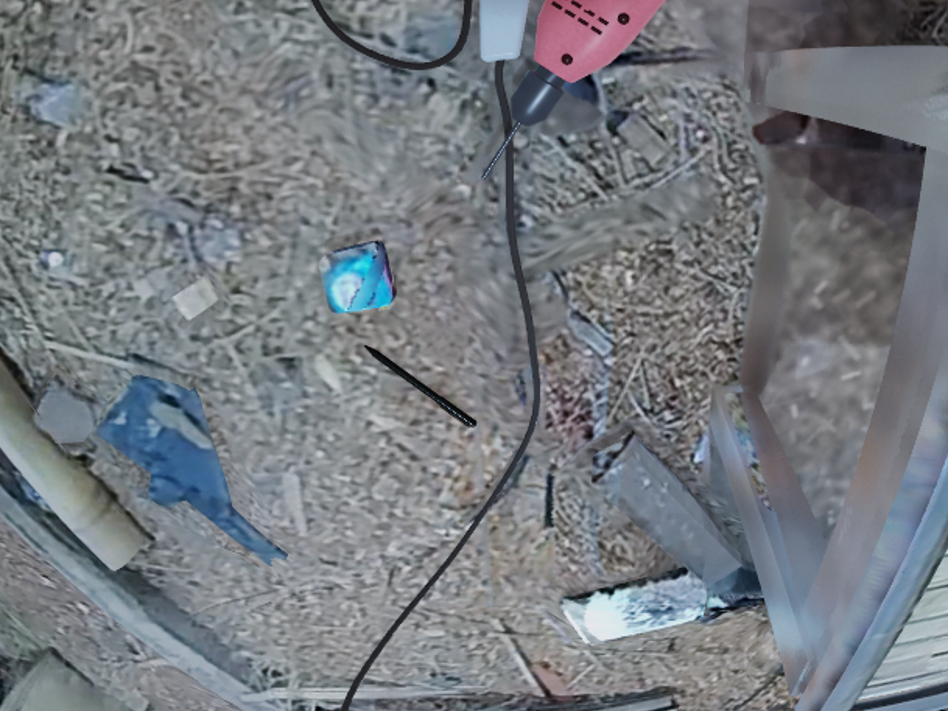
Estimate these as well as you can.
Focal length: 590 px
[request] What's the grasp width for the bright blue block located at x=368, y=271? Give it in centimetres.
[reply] 6.4 centimetres
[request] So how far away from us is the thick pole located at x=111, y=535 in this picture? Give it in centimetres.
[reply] 64.2 centimetres
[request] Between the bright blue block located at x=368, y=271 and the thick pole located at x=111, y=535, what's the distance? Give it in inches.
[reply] 22.9 inches
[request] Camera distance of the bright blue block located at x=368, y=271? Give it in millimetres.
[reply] 493 millimetres
